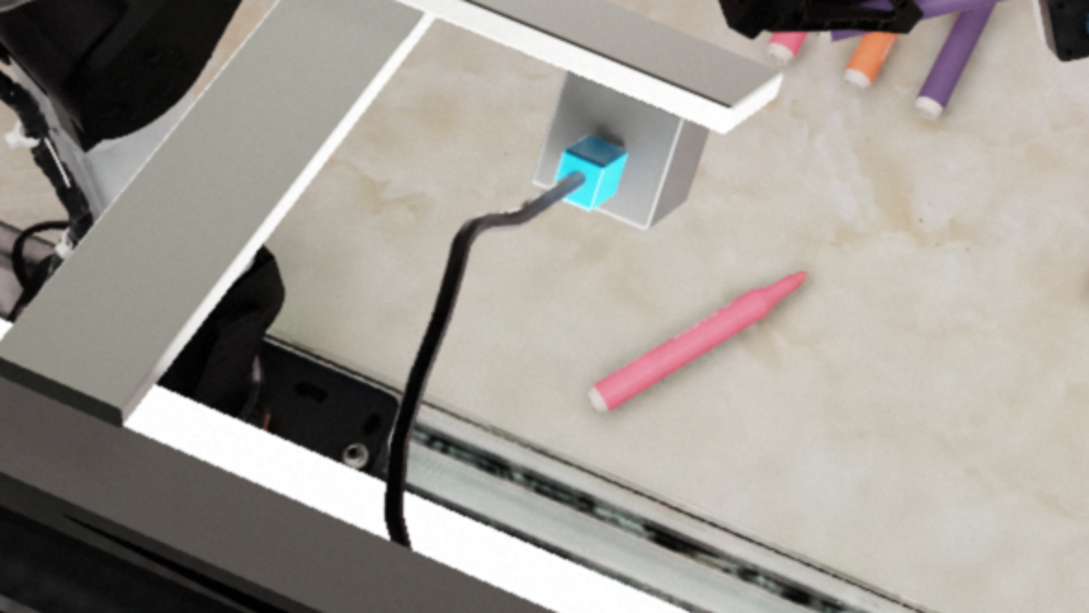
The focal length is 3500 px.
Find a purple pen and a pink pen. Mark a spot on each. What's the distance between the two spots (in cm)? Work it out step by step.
Purple pen: at (926, 106), depth: about 174.6 cm
Pink pen: at (616, 392), depth: about 169.0 cm
Gap across the image: about 20.7 cm
Depth gap = 174.6 - 169.0 = 5.6 cm
Straight-line distance = sqrt(gap across the image^2 + depth gap^2) = sqrt(20.7^2 + 5.6^2) = 21.4 cm
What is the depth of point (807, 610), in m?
1.66
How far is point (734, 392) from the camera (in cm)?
170.4
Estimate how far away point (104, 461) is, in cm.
68.0
